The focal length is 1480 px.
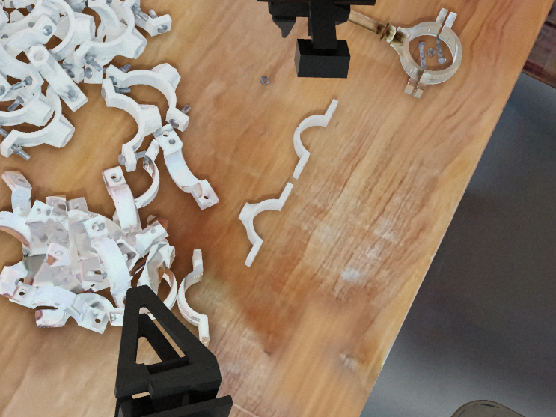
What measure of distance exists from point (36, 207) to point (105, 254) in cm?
7.2

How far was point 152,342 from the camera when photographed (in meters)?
1.03

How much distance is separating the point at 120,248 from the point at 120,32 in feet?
0.72

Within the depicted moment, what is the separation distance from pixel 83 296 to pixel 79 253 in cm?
4.1

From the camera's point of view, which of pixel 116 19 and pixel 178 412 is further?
pixel 116 19

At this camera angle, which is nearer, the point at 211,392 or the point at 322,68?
the point at 211,392

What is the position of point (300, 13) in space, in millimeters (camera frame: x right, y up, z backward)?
(19, 169, -1278)

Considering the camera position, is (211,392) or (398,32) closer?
(211,392)

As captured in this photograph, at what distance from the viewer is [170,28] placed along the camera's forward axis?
55.16 inches

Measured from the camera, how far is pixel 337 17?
1286mm

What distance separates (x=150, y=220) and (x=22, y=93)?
16.6 cm

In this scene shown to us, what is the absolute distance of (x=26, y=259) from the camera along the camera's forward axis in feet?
4.18

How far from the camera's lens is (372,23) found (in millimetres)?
1422

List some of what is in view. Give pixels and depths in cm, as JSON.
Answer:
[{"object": "loose clamp", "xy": [93, 301], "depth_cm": 126.1}]

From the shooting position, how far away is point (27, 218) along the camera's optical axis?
4.145 feet

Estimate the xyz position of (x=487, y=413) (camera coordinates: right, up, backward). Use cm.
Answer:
(25.6, -25.0, -180.8)

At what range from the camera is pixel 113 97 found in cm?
134.5

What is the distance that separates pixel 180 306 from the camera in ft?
4.18
